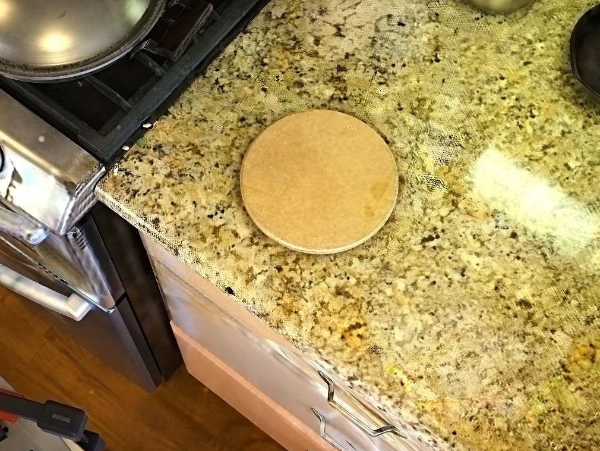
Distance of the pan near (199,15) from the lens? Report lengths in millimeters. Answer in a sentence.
From the viewpoint of this photo, the pan near (199,15) is 1054 mm away.
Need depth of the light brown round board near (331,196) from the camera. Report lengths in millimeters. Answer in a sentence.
From the viewpoint of this photo, the light brown round board near (331,196) is 1107 mm away.
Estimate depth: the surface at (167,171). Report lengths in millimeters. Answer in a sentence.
The distance between the lens and the surface at (167,171) is 1127 mm.
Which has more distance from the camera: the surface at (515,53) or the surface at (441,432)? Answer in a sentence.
Looking at the surface at (441,432) and the surface at (515,53), the one further back is the surface at (515,53).
